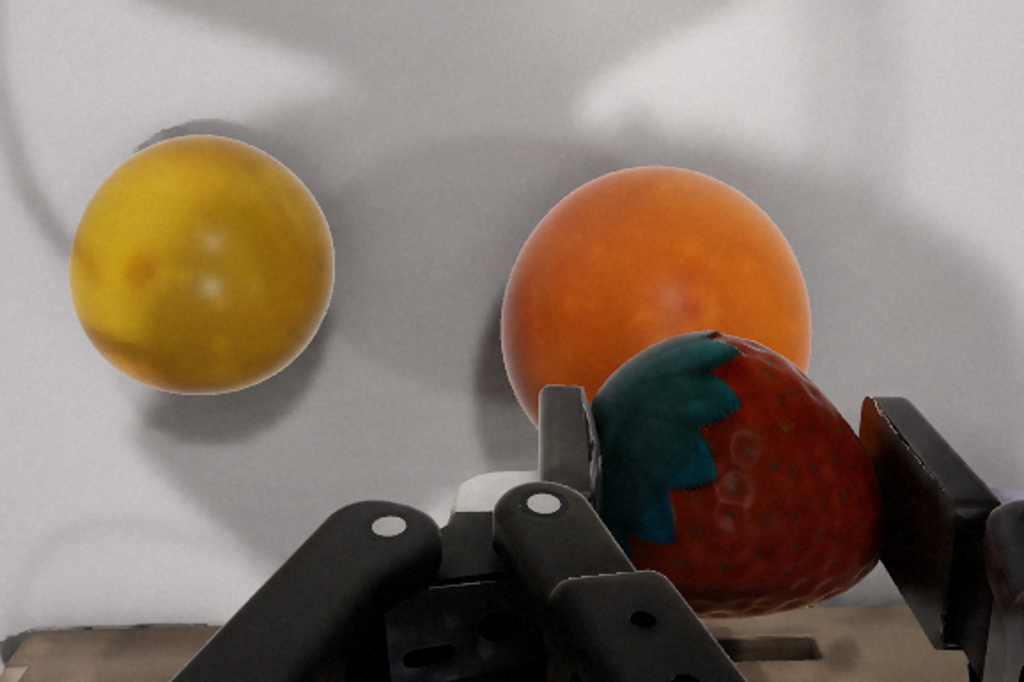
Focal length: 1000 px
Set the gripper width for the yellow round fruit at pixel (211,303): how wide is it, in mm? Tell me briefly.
58 mm

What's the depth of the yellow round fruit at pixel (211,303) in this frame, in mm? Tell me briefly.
Its depth is about 210 mm.

